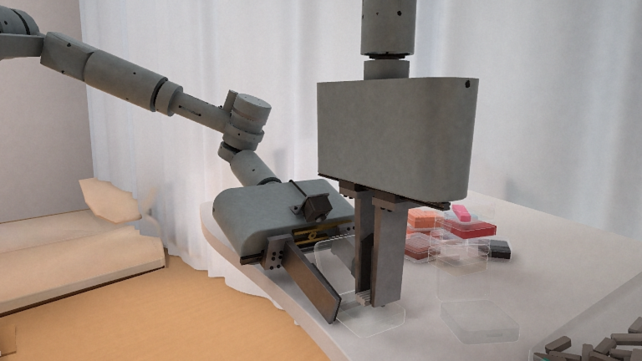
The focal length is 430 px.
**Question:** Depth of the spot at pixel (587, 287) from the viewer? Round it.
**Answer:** 0.47 meters

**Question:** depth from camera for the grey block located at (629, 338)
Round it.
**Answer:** 0.32 meters

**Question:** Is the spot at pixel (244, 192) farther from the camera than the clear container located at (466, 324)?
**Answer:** yes

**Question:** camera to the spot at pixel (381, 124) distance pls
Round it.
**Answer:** 0.32 meters

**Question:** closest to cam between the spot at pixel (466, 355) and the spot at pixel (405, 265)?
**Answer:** the spot at pixel (466, 355)

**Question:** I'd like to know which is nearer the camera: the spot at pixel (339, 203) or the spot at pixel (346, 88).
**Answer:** the spot at pixel (346, 88)

